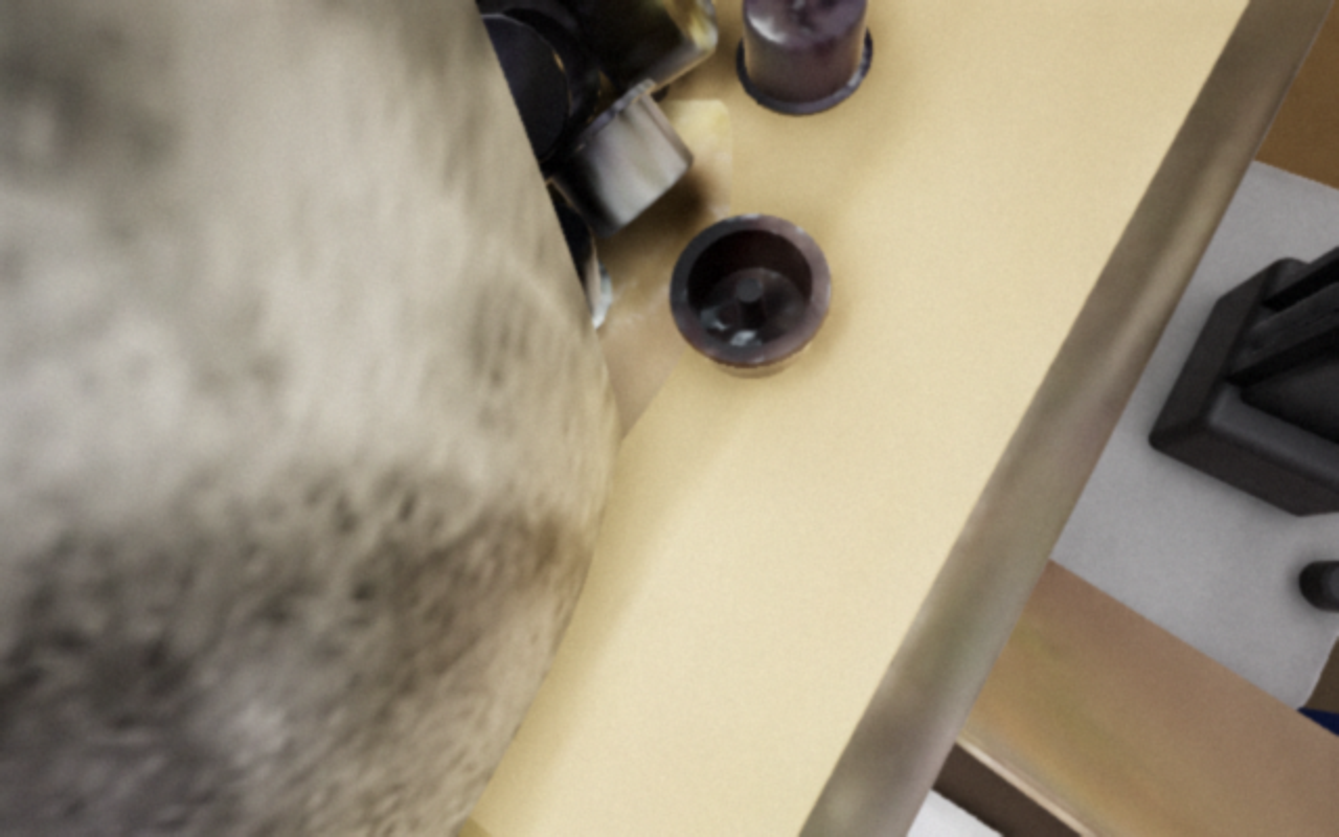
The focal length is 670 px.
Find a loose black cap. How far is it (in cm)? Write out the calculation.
Pixel: (724, 304)
Edge pixels: (694, 350), (809, 235)
Size in pixels = √((809 - 694)² + (350 - 235)²) = 163 px
Real size ≈ 2.1 cm
Distance from the camera = focal length × real size / size in pixels = 670 × 2.1 / 163 = 8.6 cm
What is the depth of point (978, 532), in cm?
8.7
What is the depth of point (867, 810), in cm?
8.2
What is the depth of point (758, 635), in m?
0.086
